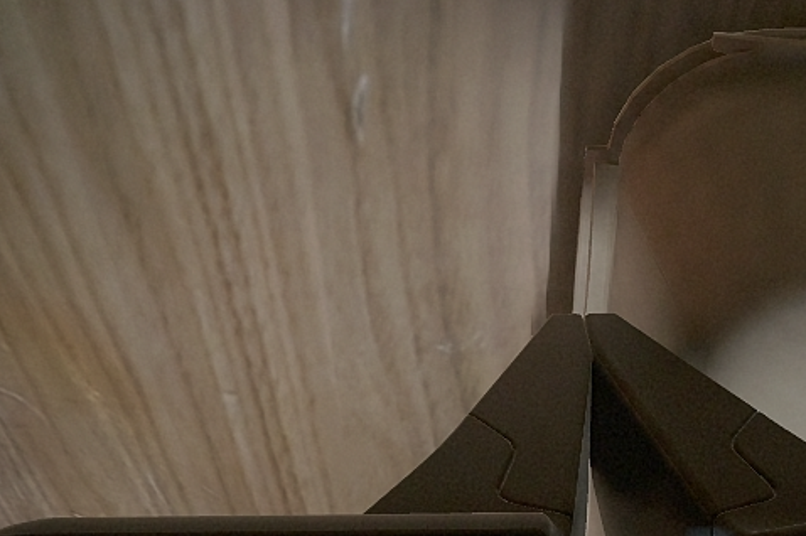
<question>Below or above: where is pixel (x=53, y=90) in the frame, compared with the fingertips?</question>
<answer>Above.</answer>
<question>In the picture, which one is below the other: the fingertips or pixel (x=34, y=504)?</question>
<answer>Pixel (x=34, y=504).</answer>
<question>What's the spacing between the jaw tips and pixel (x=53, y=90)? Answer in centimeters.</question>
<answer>Around 11.7 centimeters.</answer>
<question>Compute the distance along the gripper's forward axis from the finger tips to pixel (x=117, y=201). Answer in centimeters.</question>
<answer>Around 6.9 centimeters.</answer>
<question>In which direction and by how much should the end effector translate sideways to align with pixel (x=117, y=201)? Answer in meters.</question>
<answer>0.093 meters to the left.</answer>
